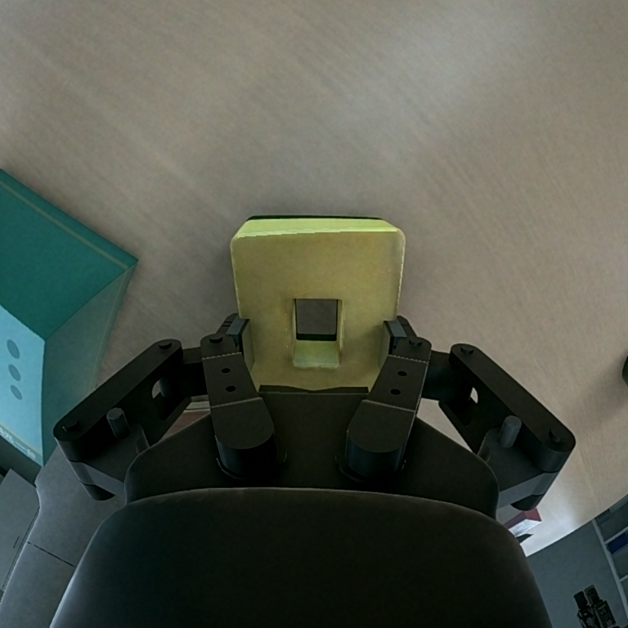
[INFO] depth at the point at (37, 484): 19 centimeters
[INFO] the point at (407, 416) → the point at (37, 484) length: 34 centimeters
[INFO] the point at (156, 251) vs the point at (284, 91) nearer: the point at (284, 91)
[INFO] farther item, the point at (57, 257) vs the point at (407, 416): the point at (57, 257)
